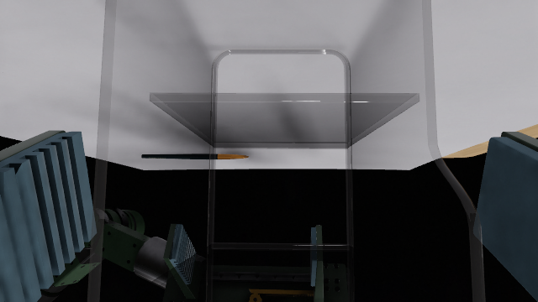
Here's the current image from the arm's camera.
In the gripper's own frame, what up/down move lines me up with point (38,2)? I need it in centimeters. The gripper should go 4.0 cm up.
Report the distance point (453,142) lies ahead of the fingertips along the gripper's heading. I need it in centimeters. 31.8 cm along the approach axis.
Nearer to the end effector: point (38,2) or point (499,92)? The nearer one: point (38,2).
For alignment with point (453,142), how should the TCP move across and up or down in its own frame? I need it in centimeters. Move 18.5 cm right and 8.3 cm down.
